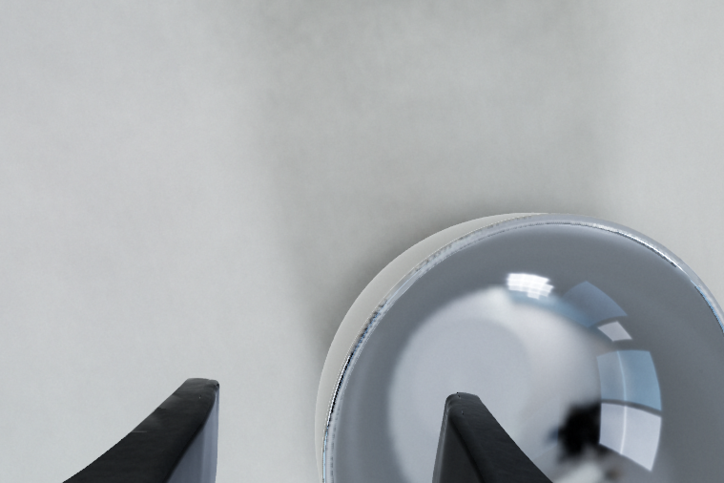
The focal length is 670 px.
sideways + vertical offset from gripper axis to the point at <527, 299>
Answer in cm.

Right: 6.7 centimetres, down: 2.8 centimetres

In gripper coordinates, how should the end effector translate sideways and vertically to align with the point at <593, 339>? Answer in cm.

Right: 9.1 centimetres, down: 4.2 centimetres

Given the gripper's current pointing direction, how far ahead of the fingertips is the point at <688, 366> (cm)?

9.1 centimetres

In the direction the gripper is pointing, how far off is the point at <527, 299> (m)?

0.116 metres

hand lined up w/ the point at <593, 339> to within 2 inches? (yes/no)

No

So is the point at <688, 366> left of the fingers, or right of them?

Right

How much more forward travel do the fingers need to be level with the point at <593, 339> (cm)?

11.2 centimetres

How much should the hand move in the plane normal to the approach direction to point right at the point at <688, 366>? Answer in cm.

Right: 11.5 centimetres, down: 4.0 centimetres

